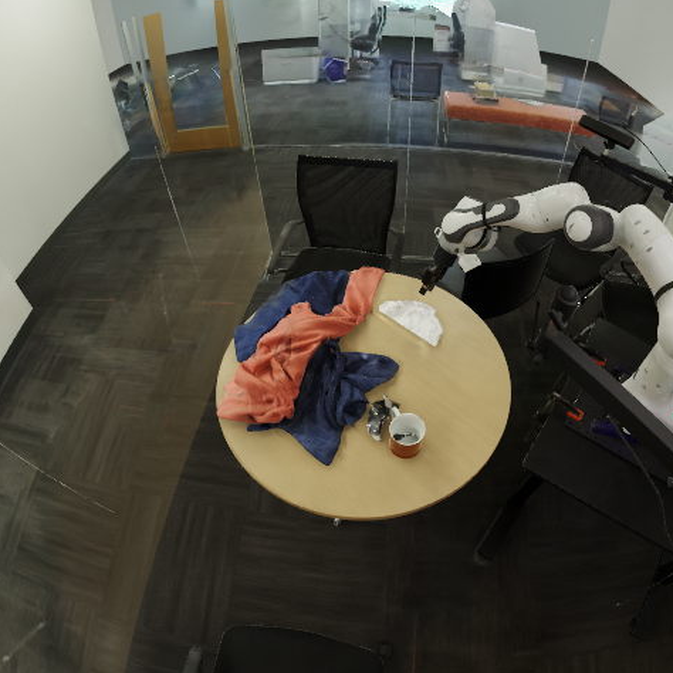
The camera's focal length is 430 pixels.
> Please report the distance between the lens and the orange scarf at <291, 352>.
125 centimetres
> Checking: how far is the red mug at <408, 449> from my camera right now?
107 centimetres
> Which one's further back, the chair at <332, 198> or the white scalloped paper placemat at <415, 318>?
the chair
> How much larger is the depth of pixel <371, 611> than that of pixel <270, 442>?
26 centimetres
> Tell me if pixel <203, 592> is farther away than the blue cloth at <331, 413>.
yes
